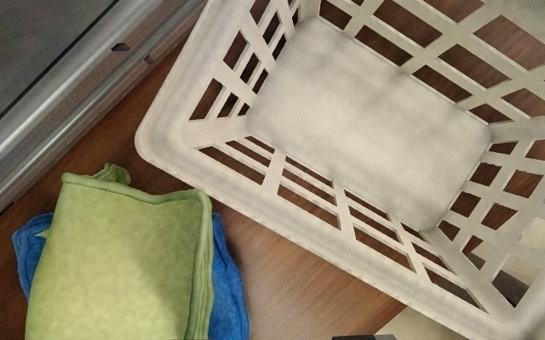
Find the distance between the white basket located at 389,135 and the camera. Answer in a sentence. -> Relative to the camera, the white basket located at 389,135 sits at a depth of 158 mm.
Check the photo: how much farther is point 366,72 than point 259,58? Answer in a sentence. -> In this image, point 366,72 is behind point 259,58 by roughly 25 mm.
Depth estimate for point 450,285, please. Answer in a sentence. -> In this image, the depth of point 450,285 is roughly 265 mm.
